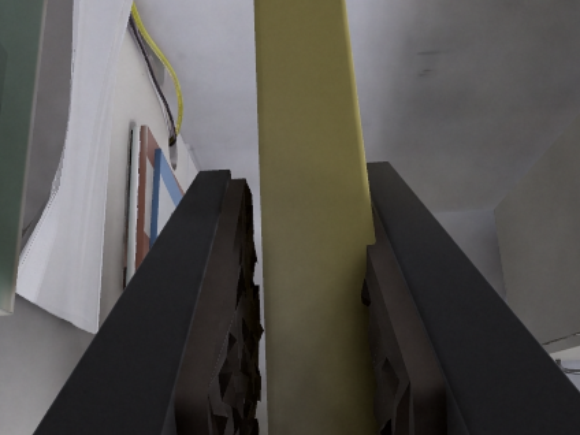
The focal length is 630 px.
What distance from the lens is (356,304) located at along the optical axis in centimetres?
5.5

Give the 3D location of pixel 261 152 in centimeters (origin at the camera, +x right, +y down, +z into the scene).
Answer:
(-0.3, -0.6, 6.2)

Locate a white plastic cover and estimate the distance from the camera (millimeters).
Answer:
(73, 211), 398 millimeters

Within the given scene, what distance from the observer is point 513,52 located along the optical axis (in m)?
0.722

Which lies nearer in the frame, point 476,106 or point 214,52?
point 214,52

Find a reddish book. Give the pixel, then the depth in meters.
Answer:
(145, 183), 0.569 meters

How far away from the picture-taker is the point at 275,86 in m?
0.065

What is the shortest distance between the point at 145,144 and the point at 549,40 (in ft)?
1.505

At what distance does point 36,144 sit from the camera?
11.85 inches

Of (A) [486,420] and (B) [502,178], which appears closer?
(A) [486,420]

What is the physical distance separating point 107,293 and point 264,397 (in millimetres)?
759

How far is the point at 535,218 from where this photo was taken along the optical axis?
1.071 m

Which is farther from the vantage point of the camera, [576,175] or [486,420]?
[576,175]

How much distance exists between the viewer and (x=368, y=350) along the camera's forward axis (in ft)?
0.173

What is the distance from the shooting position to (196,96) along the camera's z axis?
0.782 m

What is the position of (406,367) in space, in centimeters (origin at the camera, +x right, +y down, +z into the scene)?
(0.7, 0.9, 3.9)

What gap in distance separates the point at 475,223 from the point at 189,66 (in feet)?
2.571

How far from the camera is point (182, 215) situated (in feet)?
0.210

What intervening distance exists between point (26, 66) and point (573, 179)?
2.811 feet
